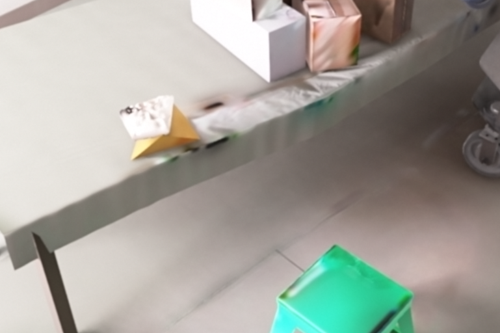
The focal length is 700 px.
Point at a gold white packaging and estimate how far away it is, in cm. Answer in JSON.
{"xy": [174, 129], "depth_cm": 172.2}
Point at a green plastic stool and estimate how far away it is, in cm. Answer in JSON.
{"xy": [355, 319], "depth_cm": 157.9}
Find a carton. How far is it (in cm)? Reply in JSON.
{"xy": [320, 4], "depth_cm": 193.9}
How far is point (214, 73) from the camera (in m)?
2.00
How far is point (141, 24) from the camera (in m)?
2.25
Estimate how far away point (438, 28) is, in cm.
210.3
